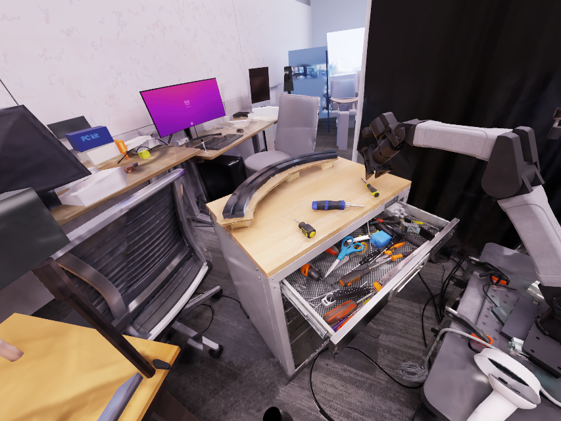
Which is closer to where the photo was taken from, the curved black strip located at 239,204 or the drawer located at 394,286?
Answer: the drawer
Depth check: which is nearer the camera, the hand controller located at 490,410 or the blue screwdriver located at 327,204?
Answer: the hand controller
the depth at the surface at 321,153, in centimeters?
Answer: 104.5 centimetres
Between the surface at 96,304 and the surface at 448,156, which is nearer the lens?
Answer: the surface at 96,304
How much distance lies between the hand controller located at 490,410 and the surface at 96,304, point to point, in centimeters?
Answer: 96.9 centimetres
